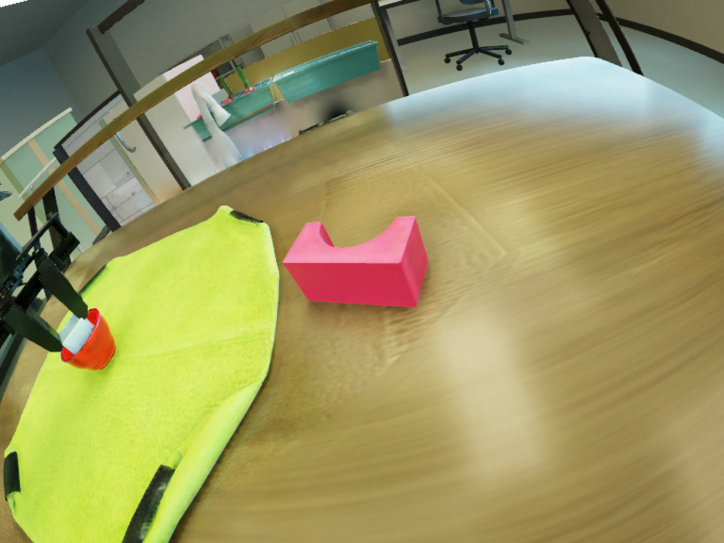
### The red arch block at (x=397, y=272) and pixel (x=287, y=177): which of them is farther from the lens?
Pixel (x=287, y=177)

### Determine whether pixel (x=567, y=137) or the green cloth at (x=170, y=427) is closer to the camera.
The green cloth at (x=170, y=427)

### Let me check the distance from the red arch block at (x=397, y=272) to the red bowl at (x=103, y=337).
20.3 centimetres

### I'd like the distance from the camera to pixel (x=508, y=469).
9.3 centimetres

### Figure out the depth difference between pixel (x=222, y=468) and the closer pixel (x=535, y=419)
2.4 centimetres

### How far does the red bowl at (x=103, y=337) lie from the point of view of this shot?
19.1 centimetres

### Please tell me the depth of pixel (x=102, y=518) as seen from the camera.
11.4 centimetres

